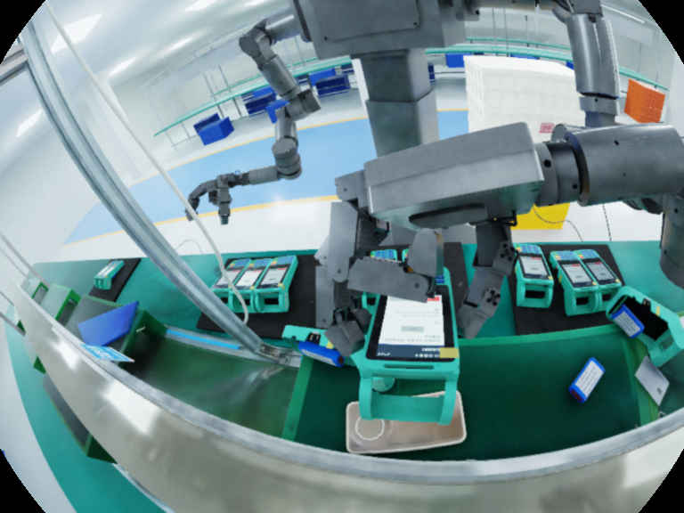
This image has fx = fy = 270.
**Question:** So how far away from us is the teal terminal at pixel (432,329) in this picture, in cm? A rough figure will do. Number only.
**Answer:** 21

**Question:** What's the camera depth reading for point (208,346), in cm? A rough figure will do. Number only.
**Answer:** 62

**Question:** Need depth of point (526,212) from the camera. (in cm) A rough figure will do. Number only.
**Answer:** 18

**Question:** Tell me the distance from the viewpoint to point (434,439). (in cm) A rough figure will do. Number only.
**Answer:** 28

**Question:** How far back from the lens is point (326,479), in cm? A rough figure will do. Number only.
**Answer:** 22

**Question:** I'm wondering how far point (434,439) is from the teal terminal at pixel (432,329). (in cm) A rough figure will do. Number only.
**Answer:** 20

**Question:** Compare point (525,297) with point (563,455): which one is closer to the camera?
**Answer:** point (563,455)

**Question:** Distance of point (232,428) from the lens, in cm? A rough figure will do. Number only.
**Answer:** 28

